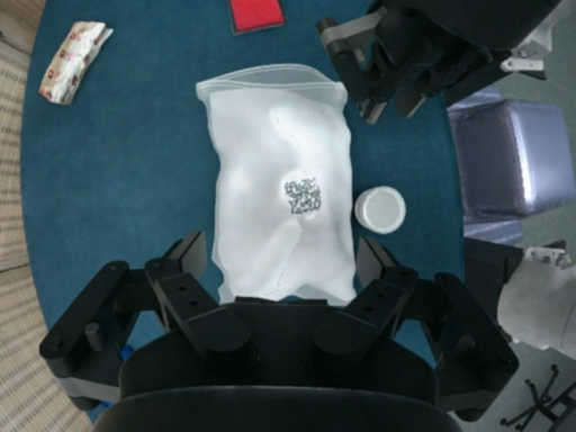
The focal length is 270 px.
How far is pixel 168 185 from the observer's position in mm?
325

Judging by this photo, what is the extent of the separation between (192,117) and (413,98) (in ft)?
0.862

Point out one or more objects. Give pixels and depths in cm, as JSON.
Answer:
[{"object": "white zip bag", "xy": [252, 145], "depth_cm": 25.4}]

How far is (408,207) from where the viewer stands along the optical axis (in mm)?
336

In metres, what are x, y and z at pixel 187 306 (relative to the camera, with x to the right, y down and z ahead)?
(-0.028, 0.025, 0.070)

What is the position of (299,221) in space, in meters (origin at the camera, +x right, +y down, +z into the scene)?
(0.010, 0.004, 0.242)

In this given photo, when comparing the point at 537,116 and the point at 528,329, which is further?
the point at 537,116

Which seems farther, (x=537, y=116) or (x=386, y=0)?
(x=537, y=116)

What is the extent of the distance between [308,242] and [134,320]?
6.82 inches

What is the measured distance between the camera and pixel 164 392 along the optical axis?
27 mm

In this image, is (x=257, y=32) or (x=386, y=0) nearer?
(x=386, y=0)

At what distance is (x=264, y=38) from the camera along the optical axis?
0.319 meters

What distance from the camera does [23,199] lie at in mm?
315

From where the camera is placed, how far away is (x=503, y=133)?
1.125ft

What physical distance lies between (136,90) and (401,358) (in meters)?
0.413

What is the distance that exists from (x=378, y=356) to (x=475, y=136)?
0.524m

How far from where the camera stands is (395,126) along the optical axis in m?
0.330

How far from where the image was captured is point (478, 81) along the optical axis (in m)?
0.436
